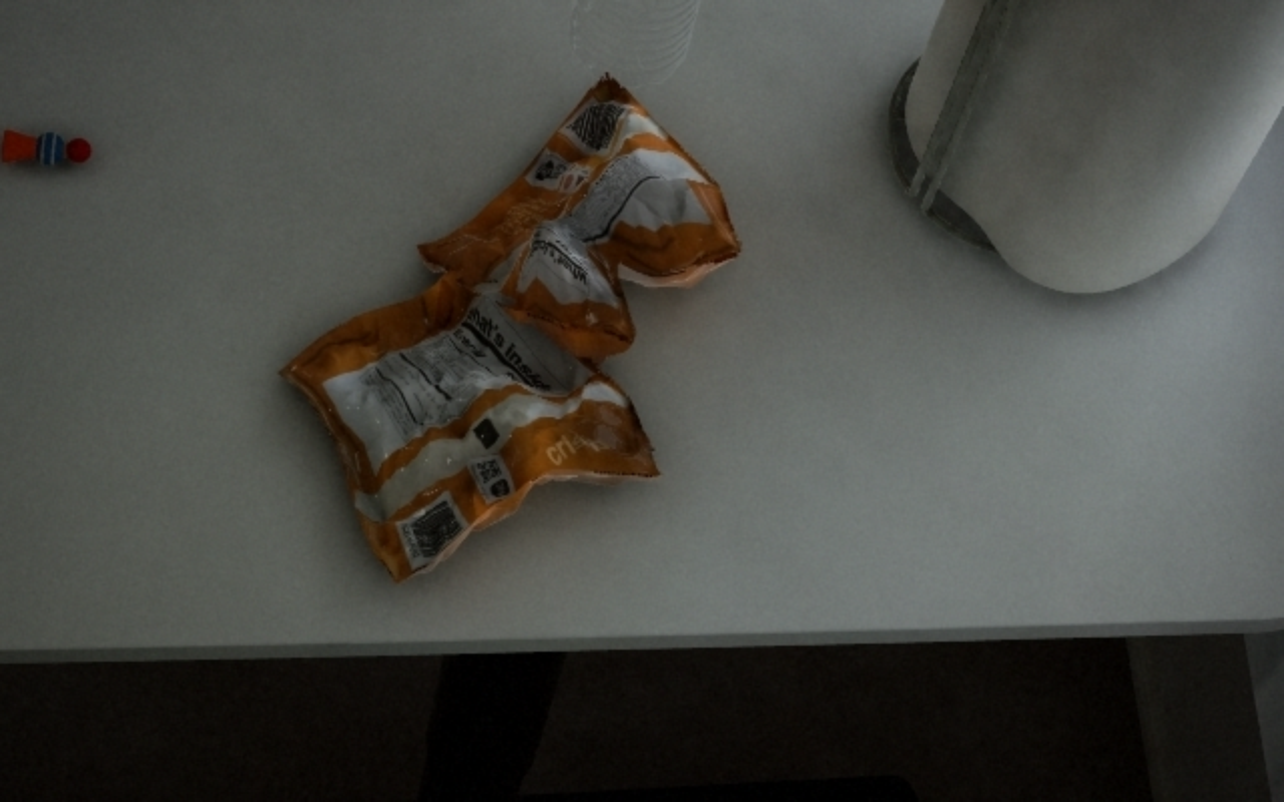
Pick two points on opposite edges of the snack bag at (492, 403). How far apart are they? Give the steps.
Actual size: about 13.1 cm
Opposite edges: (345, 476), (587, 357)
Size in pixels = sqrt((587 - 345)^2 + (476 - 357)^2) = 270 px
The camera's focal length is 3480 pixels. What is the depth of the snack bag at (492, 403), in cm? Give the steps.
Distance = focal length * actual size / size in pixels = 3480 * 13.1 / 270 = 168.8 cm
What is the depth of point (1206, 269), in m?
1.756
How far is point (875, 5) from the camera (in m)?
1.801
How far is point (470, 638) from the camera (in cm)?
160.8
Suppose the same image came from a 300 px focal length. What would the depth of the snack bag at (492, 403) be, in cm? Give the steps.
Distance = focal length * actual size / size in pixels = 300 * 13.1 / 270 = 14.6 cm
